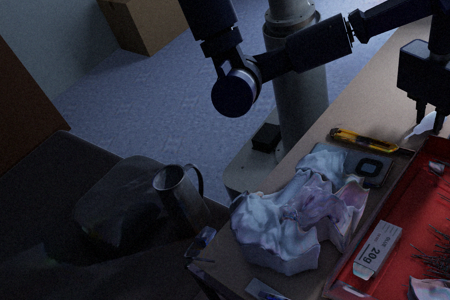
[INFO] depth to the crumpled pinkish packet: 24 inches.
[INFO] the mug depth (from camera): 41 inches.
[INFO] distance camera to the small glue carton seen at (363, 270): 23 inches.
